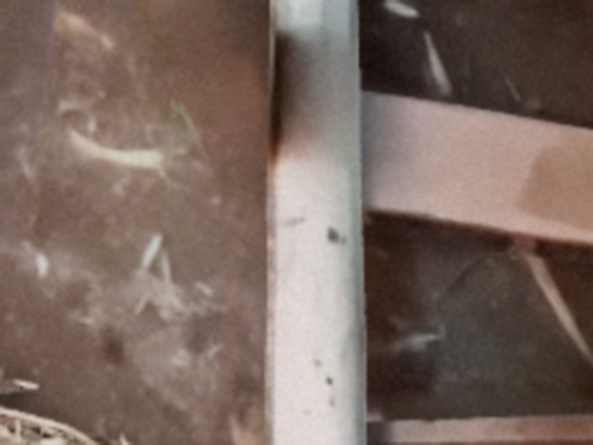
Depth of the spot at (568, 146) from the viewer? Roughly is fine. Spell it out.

sixty-two centimetres

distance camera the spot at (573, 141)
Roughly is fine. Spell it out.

sixty-two centimetres

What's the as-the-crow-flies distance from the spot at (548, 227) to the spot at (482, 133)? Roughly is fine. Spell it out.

six centimetres

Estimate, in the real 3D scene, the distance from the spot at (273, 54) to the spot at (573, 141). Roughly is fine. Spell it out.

seventeen centimetres

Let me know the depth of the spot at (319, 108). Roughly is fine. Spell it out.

fifty-three centimetres

